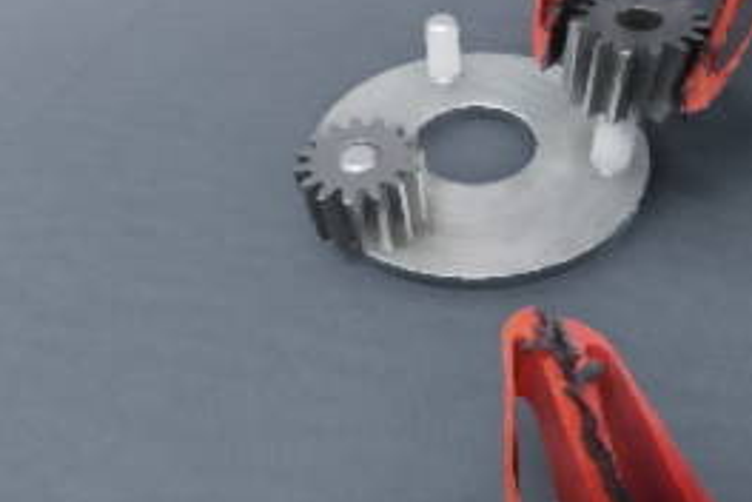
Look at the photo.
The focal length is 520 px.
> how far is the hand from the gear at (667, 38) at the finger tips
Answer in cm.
Around 10.3 cm, I'd say.
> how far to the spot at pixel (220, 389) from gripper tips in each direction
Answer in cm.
8.9 cm left, 4.4 cm down and 3.1 cm forward, gripper frame.
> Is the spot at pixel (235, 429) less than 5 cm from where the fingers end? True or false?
false
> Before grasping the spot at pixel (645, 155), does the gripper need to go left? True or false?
false
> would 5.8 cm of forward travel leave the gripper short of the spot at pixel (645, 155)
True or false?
true
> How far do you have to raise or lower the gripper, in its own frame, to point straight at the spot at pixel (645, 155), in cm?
About 0.2 cm up.
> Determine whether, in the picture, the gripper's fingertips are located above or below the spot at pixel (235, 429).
In the picture, the gripper's fingertips are above the spot at pixel (235, 429).
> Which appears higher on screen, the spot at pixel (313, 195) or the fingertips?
In the picture, the spot at pixel (313, 195) appears higher than the fingertips.
